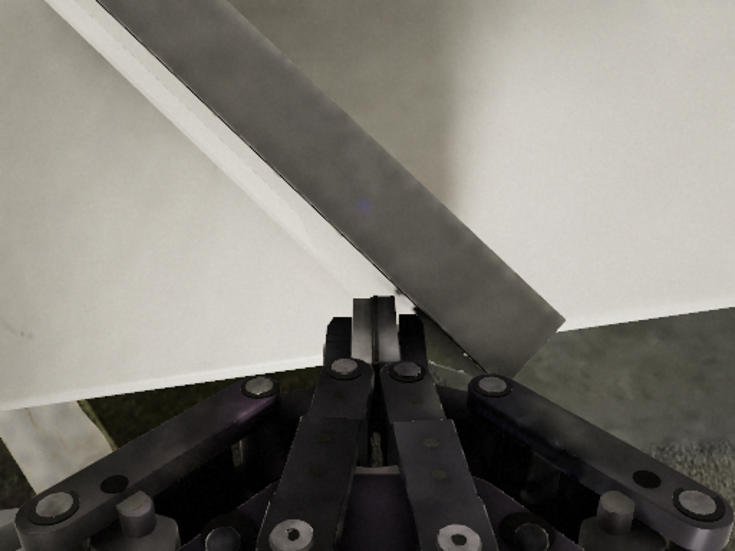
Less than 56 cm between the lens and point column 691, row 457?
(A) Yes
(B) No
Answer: B
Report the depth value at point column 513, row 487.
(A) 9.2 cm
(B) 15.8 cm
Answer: B
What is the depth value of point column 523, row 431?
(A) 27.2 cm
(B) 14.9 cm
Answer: B
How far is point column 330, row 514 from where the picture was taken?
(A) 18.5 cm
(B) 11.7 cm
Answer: B
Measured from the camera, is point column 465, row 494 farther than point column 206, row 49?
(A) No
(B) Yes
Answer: A
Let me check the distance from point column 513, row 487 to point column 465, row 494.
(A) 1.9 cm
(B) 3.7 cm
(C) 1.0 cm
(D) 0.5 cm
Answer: B
